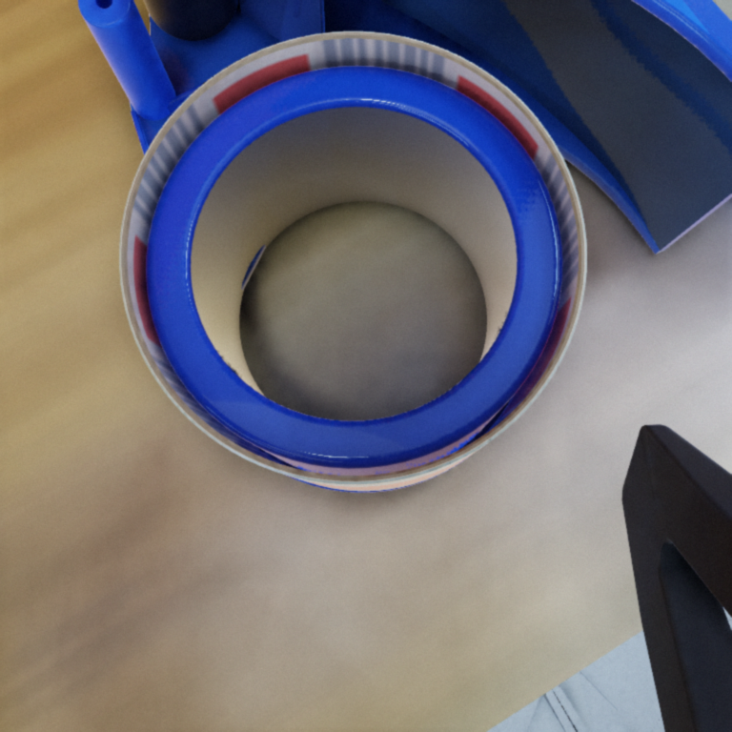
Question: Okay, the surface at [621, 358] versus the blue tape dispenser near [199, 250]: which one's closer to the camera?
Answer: The blue tape dispenser near [199, 250]

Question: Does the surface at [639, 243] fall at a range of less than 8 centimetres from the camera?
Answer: No

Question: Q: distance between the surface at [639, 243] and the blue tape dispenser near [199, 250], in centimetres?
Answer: 10.5 centimetres

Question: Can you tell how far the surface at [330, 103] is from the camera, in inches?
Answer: 5.7 inches

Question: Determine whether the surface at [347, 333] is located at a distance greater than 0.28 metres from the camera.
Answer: No

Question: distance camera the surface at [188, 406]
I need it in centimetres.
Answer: 13.1 centimetres

